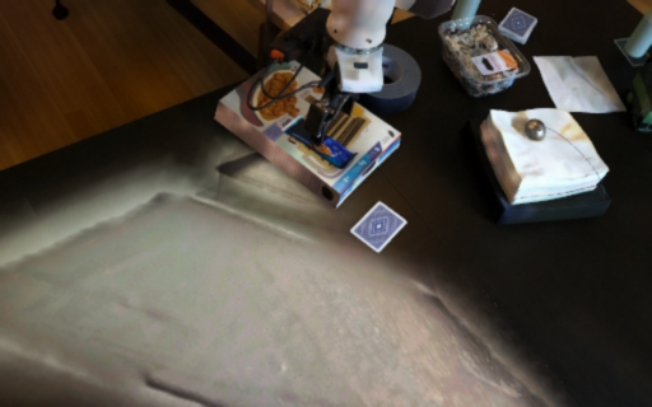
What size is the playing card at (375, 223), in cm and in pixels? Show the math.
Physical span ≈ 6.4 cm
Edges: (365, 214), (392, 239)
Apparent span = sqrt((392 - 365)^2 + (239 - 214)^2) = 37 px
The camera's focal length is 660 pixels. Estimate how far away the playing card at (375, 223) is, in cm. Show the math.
Distance = focal length * physical span / apparent span = 660 * 6.4 / 37 = 114.2 cm
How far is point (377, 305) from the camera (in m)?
1.07
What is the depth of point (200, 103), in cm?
126.0
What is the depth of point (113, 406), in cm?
92.5
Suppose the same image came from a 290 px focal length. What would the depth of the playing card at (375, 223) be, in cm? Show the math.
Distance = focal length * physical span / apparent span = 290 * 6.4 / 37 = 50.2 cm
